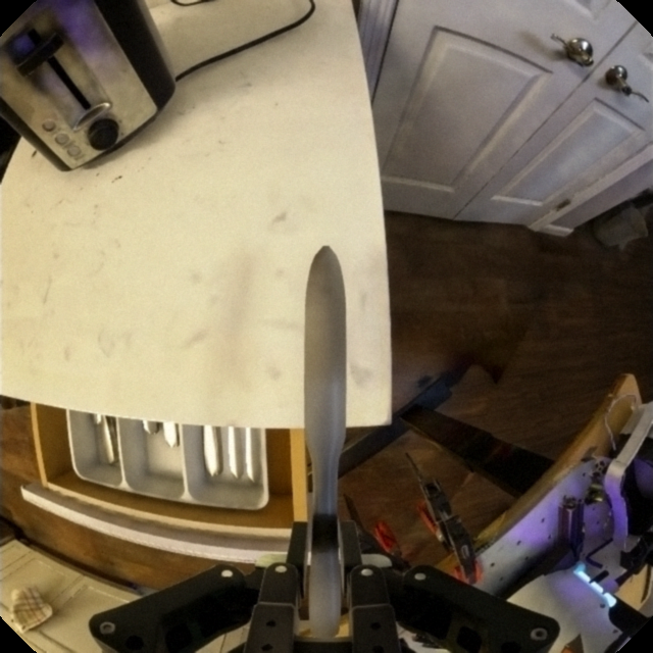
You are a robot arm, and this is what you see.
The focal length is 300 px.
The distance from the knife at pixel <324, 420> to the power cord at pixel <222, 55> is 366 millimeters.
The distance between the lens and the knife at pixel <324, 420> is 135 millimeters.
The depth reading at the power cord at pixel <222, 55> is 219 millimeters.
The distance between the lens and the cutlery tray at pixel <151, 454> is 339 millimeters.
